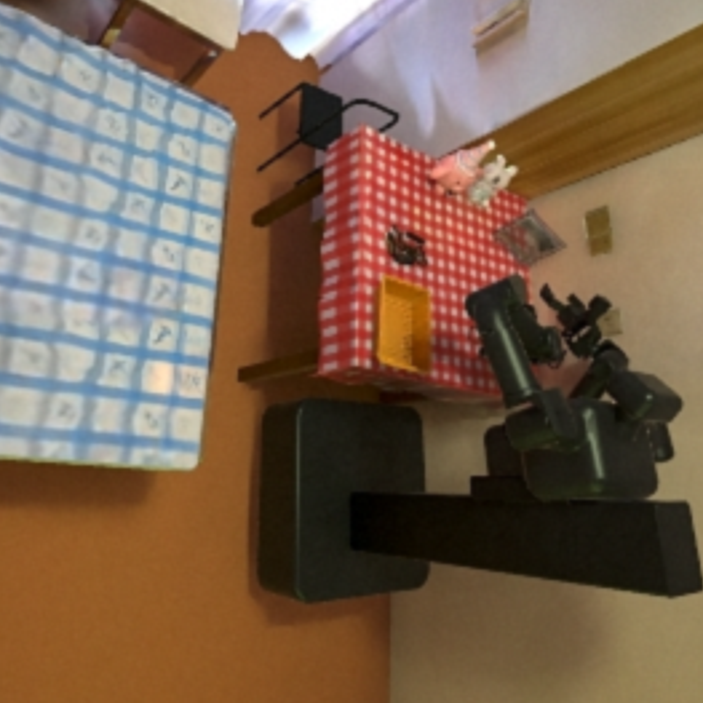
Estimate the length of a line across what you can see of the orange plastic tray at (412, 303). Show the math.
Actual size ≈ 25.5 cm
Opposite edges: (402, 280), (402, 368)
Apparent size = 368 − 280 = 88 px
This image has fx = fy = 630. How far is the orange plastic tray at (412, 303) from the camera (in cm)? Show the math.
Distance from the camera = focal length × actual size ÷ apparent size = 630 × 25.5 ÷ 88 = 182.6 cm
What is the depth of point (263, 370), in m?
2.178
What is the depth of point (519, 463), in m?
1.568
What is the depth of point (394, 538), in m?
1.884
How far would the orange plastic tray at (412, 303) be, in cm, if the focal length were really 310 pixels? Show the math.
Distance from the camera = focal length × actual size ÷ apparent size = 310 × 25.5 ÷ 88 = 89.8 cm
